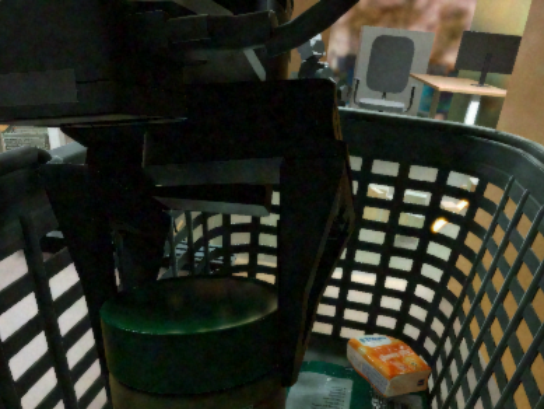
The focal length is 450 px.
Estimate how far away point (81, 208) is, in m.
0.159
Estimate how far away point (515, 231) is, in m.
0.327
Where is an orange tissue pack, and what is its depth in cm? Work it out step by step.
Pixel: (410, 376)
Opposite edges: (358, 336), (416, 391)
Size in the image = √((416 - 358)² + (391 - 336)²) = 80 px
Actual size ≈ 7.7 cm
Depth = focal length × actual size / size in the image = 450 × 7.7 / 80 = 43.3 cm
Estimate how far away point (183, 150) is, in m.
0.152
